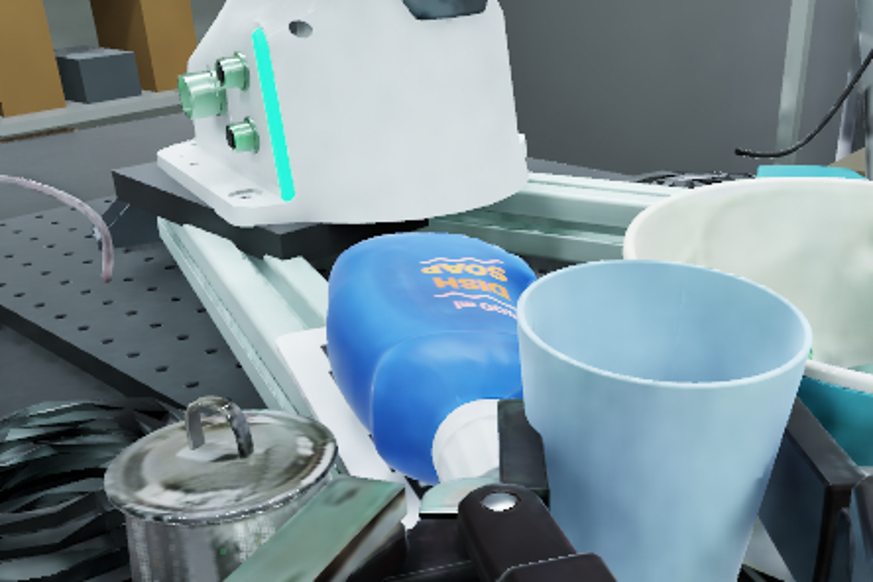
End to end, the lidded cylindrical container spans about six centimetres.
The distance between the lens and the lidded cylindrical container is twenty-three centimetres.
